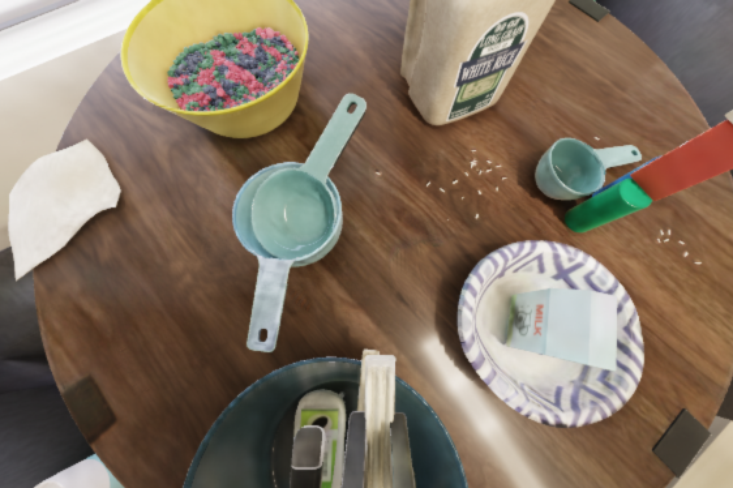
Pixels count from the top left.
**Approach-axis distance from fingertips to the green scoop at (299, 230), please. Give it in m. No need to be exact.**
0.17 m

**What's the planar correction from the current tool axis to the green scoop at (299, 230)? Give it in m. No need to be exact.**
left by 0.08 m, up by 0.05 m

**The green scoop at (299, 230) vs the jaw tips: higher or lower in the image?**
higher

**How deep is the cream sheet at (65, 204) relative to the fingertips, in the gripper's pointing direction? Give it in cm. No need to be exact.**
19 cm

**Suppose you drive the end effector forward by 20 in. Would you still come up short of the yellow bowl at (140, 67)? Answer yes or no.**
no

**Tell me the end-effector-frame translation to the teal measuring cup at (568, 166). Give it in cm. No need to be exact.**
right by 21 cm, up by 11 cm, forward by 22 cm

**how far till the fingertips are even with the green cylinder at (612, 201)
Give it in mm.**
144 mm

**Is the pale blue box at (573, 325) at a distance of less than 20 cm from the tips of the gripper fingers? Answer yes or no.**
yes

